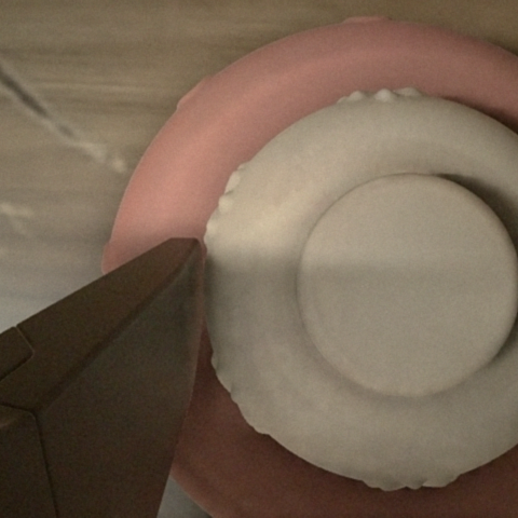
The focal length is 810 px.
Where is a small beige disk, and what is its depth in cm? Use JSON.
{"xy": [434, 263], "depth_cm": 9.2}
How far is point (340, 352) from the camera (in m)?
0.09
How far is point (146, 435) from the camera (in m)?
0.09
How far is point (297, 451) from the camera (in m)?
0.10
